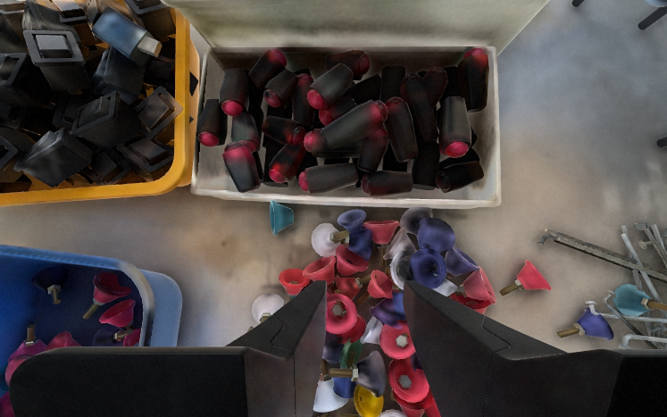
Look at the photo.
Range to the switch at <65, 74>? 16.4cm
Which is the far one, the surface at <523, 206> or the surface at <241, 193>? The surface at <523, 206>
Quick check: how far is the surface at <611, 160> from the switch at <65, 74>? 36.9cm
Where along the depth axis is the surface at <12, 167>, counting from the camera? 16.9cm
